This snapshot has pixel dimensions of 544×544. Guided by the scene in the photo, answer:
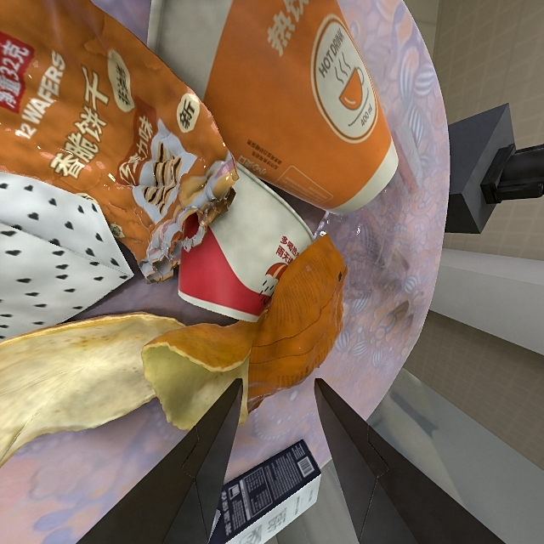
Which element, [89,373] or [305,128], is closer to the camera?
[305,128]

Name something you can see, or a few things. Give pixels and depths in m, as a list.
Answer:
- orange snack bag (292, 319): 0.100 m

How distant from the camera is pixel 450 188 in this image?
269mm

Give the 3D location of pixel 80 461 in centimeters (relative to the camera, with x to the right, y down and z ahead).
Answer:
(-13.9, 13.8, 12.3)

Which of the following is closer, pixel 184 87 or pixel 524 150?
pixel 184 87

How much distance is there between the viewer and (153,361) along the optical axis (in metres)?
0.095

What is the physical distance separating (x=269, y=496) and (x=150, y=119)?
1.096 ft

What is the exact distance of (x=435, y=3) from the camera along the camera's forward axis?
3.062ft

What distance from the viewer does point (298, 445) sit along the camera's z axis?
0.753 feet

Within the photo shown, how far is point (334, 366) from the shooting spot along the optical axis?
0.749 ft

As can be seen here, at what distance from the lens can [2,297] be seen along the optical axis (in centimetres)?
7.4

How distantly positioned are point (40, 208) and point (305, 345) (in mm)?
146

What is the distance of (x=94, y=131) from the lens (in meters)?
0.079

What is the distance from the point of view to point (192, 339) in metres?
0.094

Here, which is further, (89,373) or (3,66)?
(89,373)

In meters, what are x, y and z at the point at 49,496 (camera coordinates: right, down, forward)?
(-0.157, 0.159, 0.120)

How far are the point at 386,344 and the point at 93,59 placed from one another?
1.258ft

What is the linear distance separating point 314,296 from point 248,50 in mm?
116
